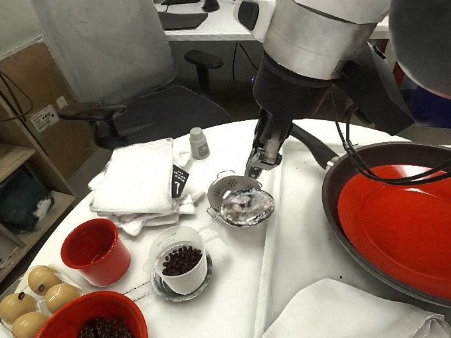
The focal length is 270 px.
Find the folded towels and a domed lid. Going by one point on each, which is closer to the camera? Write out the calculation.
Folded towels: at (138, 177), depth ~ 53.0 cm
Domed lid: at (235, 209), depth ~ 45.2 cm
Depths: 45.2 < 53.0
Closer: domed lid
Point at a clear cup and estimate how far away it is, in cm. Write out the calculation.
Position in the image: (210, 231)
Edge pixels: (163, 280), (204, 225)
Size in the image = sqrt((204 - 163)**2 + (280 - 225)**2) = 69 px
Actual size ~ 9.6 cm
Depth = focal length * actual size / size in the image = 270 * 9.6 / 69 = 37.6 cm
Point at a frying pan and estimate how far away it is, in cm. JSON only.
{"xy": [338, 175], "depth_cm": 51.1}
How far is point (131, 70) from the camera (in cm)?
132.2
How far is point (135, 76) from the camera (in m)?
1.347
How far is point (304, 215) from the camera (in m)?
0.496
